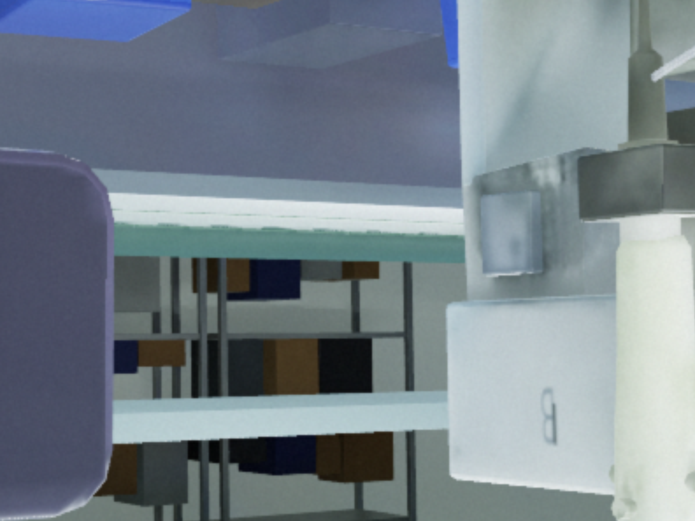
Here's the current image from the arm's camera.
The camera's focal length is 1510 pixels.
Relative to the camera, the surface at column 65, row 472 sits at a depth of 21.6 centimeters.
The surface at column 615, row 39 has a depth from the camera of 98.9 centimeters.
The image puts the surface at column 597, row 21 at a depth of 98.2 centimeters.
